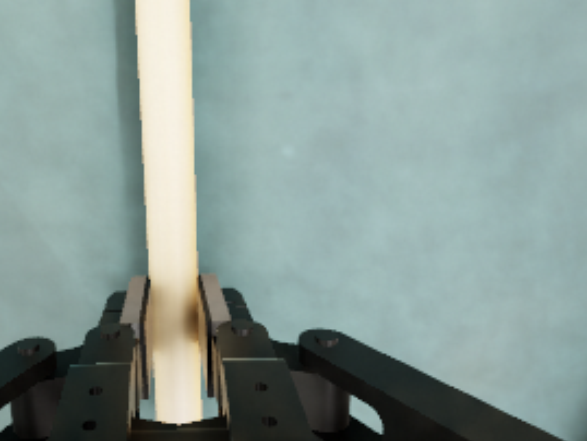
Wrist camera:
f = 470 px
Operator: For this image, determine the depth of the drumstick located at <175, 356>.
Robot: 5.7 inches
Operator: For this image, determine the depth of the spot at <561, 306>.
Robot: 8.5 inches
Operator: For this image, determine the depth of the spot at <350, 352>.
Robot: 4.3 inches
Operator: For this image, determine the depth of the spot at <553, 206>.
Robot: 8.0 inches
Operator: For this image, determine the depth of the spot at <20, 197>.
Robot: 5.7 inches
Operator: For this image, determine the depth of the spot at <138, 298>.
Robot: 5.1 inches
